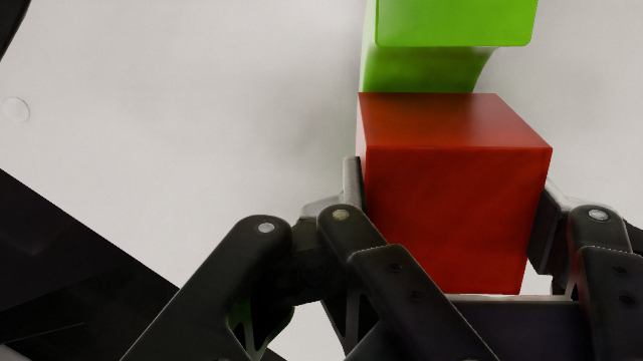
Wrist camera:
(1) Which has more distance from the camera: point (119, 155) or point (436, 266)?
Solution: point (119, 155)
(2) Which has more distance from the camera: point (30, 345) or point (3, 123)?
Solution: point (30, 345)
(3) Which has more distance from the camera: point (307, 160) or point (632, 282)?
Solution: point (307, 160)
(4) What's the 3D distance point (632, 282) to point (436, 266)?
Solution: roughly 64 millimetres
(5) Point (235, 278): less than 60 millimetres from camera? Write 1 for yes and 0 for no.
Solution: 0
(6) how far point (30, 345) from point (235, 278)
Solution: roughly 1750 millimetres
